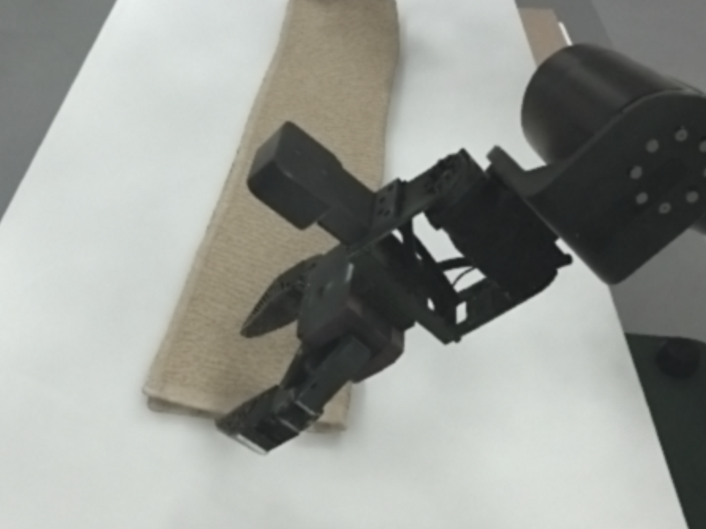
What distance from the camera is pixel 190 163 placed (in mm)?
891

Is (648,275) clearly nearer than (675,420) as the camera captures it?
No

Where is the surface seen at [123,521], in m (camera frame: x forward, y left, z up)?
(0.562, 0.161, -0.181)

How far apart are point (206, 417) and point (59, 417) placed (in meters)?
0.114

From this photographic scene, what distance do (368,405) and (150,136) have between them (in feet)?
1.456

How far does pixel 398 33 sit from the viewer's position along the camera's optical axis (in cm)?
114.3

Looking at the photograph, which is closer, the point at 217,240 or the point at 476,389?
the point at 476,389

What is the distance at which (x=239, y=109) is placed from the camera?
3.222 feet

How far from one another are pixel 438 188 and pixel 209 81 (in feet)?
2.100

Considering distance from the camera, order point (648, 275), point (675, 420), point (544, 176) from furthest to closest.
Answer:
point (648, 275) > point (675, 420) > point (544, 176)

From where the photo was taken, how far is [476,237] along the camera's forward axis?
46.9 cm

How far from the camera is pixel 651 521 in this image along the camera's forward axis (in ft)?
1.980

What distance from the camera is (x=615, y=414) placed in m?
0.677

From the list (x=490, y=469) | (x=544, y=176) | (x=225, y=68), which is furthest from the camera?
(x=225, y=68)

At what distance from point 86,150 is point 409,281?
0.507 meters

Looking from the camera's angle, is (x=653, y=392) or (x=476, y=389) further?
(x=653, y=392)

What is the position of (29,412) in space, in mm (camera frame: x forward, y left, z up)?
(624, 253, -116)

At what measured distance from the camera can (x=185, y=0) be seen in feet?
3.920

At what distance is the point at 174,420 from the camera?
2.070 ft

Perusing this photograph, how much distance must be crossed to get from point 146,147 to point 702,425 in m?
0.937

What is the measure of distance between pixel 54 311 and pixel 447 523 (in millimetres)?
382

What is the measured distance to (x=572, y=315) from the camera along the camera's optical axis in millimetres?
763

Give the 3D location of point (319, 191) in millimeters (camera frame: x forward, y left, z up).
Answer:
(464, 19, 42)
